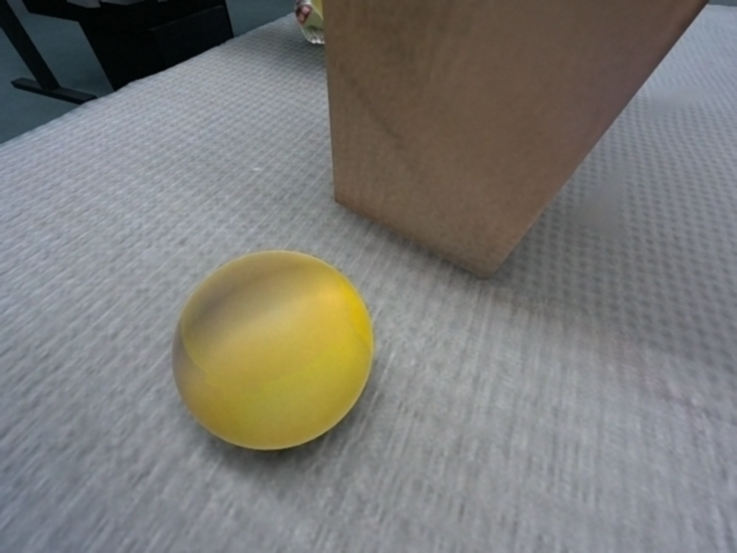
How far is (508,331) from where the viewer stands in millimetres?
158

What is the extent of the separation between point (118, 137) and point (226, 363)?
262 mm

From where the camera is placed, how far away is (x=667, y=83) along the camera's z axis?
1.151ft

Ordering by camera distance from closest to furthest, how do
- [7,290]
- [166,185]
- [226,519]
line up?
[226,519] < [7,290] < [166,185]

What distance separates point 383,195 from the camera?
18.7 centimetres

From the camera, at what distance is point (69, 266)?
0.174m

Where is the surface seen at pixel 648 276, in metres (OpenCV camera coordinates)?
(0.149, 0.000, 0.182)

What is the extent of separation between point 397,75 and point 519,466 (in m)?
0.159

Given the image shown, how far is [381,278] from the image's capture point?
0.576ft

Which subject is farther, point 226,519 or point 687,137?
point 687,137

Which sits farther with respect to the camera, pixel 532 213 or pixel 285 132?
pixel 285 132

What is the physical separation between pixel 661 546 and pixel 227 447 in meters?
0.145

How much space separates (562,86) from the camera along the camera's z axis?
11.3cm

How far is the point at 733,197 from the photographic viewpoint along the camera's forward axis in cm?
22.6

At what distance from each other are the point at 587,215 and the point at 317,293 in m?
0.196

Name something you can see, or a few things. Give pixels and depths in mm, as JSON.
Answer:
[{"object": "yellow ball", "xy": [283, 351], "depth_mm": 86}]

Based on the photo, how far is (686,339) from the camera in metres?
0.158

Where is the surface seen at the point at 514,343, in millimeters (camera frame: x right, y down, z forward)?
(66, 30, 154)
